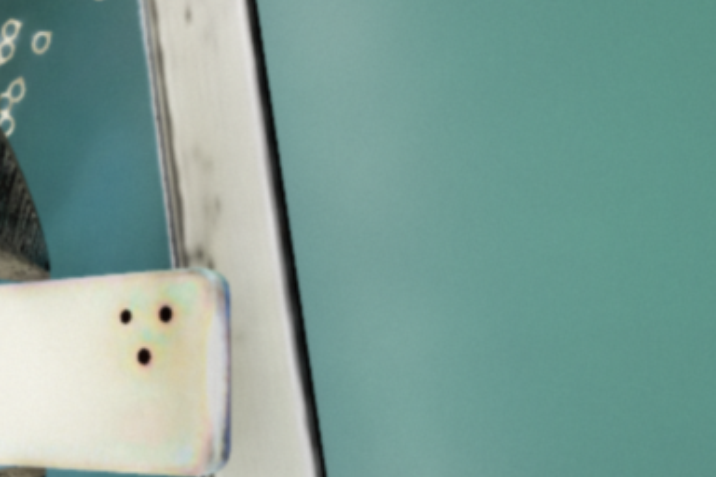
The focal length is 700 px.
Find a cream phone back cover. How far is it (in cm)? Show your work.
Location: (86, 390)
Opposite edges: (52, 279), (52, 467)
Apparent size = 467 - 279 = 188 px
Physical size ≈ 4.9 cm
Distance from the camera = focal length * physical size / apparent size = 700 * 4.9 / 188 = 18.2 cm
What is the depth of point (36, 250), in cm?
17.6
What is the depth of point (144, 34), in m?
0.247
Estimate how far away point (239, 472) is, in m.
0.217
